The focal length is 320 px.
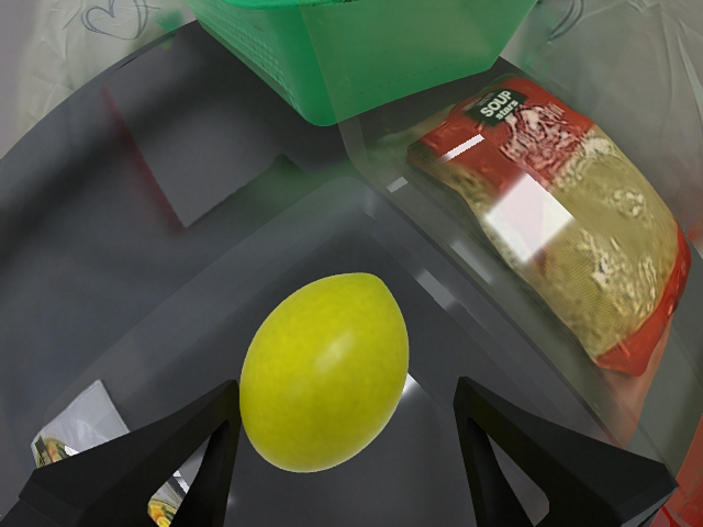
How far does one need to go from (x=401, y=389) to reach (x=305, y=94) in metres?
0.15

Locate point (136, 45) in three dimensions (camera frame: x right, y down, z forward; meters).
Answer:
(-0.286, -0.290, 0.279)

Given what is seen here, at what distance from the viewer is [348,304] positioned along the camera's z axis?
0.09 metres

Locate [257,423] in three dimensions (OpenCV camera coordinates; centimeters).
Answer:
(-2.8, 4.7, 8.2)

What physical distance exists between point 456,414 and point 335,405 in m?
0.05

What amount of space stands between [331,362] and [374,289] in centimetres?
2.7

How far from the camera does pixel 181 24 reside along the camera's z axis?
302 millimetres

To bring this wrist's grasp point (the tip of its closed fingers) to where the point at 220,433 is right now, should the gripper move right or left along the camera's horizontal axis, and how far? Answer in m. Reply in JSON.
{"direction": "left", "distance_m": 0.042}

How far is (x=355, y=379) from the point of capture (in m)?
0.08

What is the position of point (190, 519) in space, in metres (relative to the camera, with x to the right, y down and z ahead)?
(-0.048, 0.077, 0.063)

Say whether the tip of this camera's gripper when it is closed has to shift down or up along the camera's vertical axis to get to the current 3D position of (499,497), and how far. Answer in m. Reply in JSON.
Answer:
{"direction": "down", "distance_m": 0.025}

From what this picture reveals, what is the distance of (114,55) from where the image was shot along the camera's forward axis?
10.53 inches

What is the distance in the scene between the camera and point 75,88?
0.838 ft

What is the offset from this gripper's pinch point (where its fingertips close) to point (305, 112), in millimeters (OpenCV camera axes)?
(-27, -138, 75)

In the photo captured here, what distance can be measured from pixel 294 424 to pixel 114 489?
0.05 metres

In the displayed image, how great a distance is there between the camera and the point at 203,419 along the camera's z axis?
0.237 feet

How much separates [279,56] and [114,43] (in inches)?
13.69

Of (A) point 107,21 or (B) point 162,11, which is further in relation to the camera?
(B) point 162,11

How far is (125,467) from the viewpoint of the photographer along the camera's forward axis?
41 mm

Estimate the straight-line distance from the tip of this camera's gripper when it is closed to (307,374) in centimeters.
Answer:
3.1

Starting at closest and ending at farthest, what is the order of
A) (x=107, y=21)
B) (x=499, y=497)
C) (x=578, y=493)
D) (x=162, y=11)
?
(x=578, y=493) → (x=499, y=497) → (x=107, y=21) → (x=162, y=11)

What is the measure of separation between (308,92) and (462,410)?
16.7 centimetres

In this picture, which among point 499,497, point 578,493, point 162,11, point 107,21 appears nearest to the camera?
point 578,493

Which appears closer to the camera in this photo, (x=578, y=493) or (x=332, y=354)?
(x=578, y=493)

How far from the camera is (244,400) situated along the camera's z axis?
87mm

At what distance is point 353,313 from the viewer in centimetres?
8.6

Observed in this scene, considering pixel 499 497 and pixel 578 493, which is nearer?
pixel 578 493
